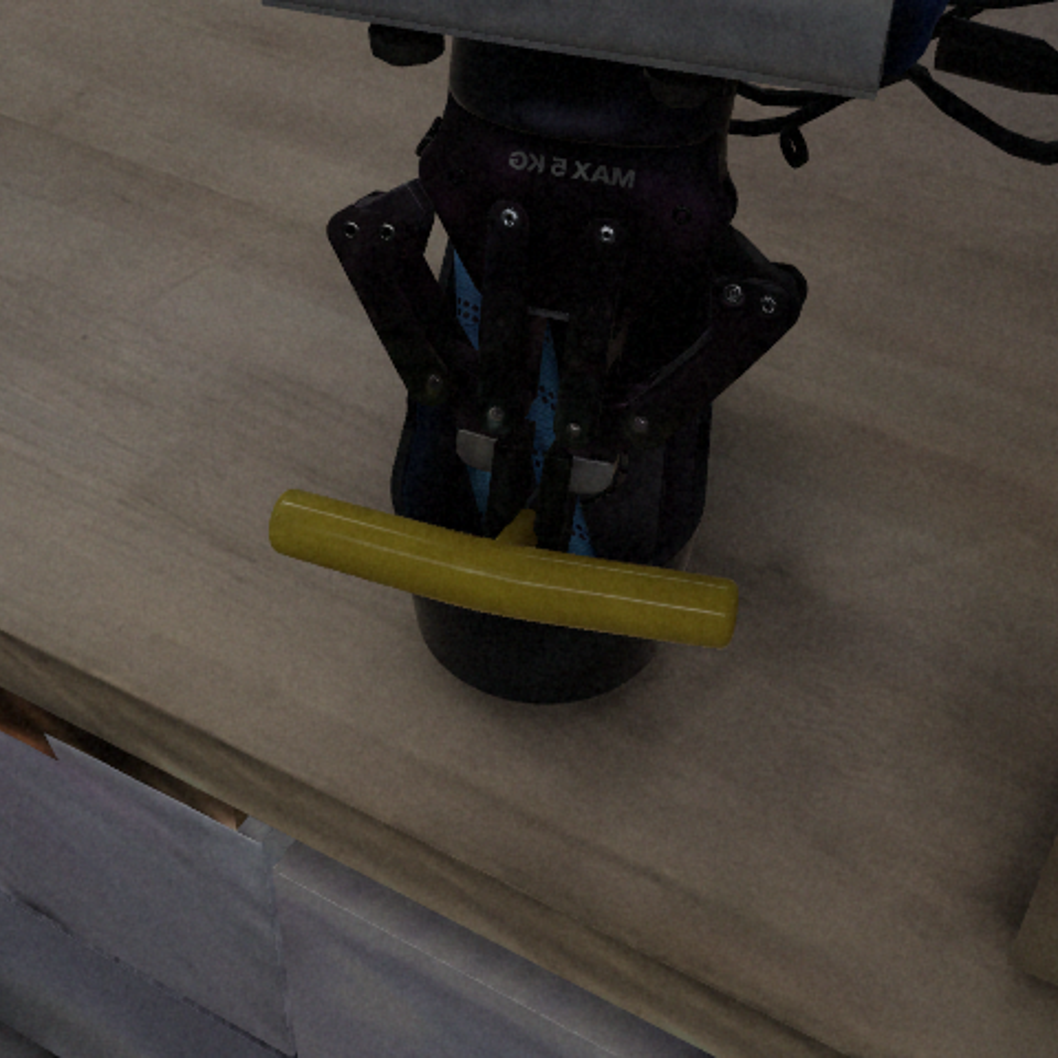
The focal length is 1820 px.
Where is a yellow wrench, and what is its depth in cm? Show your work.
Position in the image: (688, 611)
Endpoints: (273, 508), (735, 585)
Size in pixels = √((735 - 273)² + (585 - 508)²) = 468 px
True size ≈ 12.7 cm
Distance = focal length · true size / size in pixels = 1820 · 12.7 / 468 = 49.4 cm
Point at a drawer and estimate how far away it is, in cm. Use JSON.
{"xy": [212, 948], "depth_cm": 67.1}
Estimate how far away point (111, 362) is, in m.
0.691
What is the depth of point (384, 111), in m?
0.810
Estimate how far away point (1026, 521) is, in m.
0.623
